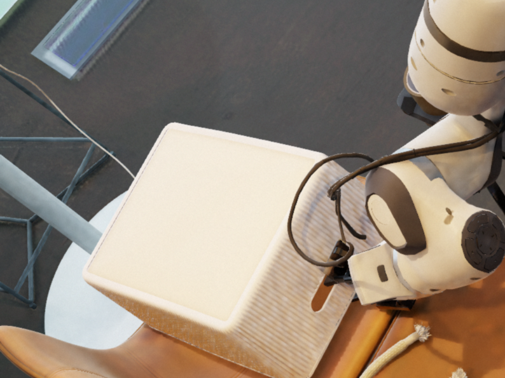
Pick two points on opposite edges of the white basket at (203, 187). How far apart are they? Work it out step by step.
Real size ≈ 32.7 cm
Edge pixels: (186, 343), (290, 145)
Apparent size = sqrt((290 - 186)^2 + (343 - 145)^2) = 224 px
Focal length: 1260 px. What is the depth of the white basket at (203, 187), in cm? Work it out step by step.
Depth = focal length * real size / apparent size = 1260 * 32.7 / 224 = 183.9 cm
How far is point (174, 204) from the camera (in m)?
1.790
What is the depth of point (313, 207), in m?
1.657
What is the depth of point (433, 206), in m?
1.436
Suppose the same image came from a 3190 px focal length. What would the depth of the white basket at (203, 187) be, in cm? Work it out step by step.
Depth = focal length * real size / apparent size = 3190 * 32.7 / 224 = 465.7 cm
